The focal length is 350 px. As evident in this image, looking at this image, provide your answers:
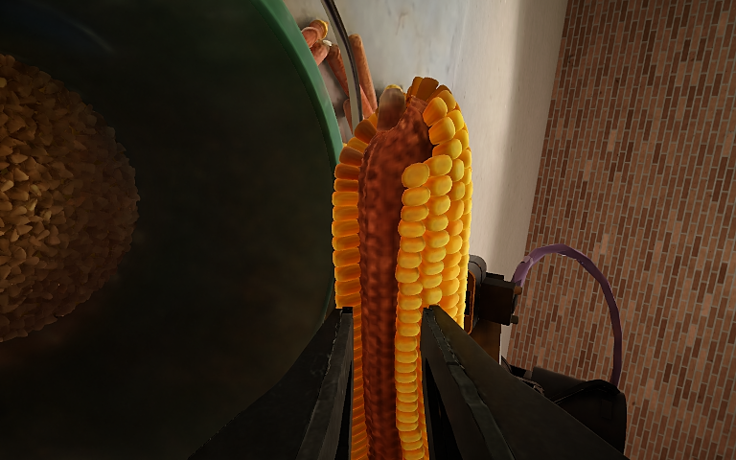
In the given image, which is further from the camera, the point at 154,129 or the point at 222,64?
the point at 154,129

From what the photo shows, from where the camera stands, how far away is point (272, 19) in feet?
0.633

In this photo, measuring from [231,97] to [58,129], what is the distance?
167 mm

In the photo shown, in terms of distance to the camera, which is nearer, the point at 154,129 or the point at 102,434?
the point at 102,434

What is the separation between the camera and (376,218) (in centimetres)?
11.4

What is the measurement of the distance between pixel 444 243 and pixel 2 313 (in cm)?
36.8

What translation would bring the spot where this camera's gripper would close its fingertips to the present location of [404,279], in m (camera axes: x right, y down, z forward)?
(0.006, -0.011, 0.009)

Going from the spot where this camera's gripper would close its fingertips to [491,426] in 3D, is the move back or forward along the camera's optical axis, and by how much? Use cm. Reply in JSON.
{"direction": "back", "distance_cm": 5.1}

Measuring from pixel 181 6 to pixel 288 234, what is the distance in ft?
0.545

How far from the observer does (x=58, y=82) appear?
0.293m

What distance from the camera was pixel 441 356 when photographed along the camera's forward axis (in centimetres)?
6.8

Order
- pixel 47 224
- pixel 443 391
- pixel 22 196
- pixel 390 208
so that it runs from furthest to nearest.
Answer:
pixel 47 224
pixel 22 196
pixel 390 208
pixel 443 391

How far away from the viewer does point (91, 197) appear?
322 millimetres

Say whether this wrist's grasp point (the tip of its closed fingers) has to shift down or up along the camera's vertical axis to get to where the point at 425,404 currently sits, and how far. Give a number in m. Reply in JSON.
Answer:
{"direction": "down", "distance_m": 0.018}

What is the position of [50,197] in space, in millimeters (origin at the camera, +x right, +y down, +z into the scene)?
(-260, -26, 290)

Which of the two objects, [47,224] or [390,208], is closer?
[390,208]

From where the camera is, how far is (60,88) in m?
0.294

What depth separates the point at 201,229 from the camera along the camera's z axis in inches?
13.13

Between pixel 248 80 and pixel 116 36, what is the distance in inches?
3.33

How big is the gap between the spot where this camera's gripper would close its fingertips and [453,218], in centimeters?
3.8

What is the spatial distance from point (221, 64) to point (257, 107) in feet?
0.112

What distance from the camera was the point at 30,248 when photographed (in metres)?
0.284

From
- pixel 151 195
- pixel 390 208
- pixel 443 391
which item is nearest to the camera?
pixel 443 391

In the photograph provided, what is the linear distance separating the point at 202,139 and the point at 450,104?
25.3 centimetres

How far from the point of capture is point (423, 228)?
0.103m

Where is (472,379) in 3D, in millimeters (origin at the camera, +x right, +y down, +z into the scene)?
(17, 24, 58)

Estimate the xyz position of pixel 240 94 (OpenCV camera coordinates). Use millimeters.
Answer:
(-89, -95, 248)
